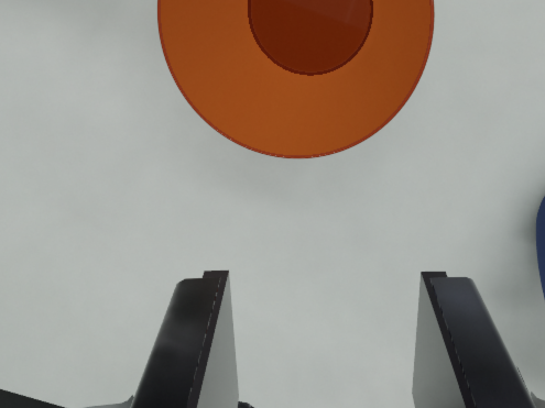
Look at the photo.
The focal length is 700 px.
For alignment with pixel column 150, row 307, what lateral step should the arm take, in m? 0.077 metres left.
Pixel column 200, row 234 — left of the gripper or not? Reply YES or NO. YES.
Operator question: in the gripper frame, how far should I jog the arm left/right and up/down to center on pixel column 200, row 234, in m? 0.051 metres left, 0.068 metres down.
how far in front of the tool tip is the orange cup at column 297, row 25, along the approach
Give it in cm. 19.5 centimetres.
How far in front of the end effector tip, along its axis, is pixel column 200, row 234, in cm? 19.7 centimetres.
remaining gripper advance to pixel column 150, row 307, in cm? 19.7 centimetres.
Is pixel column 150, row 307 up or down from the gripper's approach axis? Down.
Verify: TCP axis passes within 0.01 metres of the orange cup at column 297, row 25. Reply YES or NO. NO.
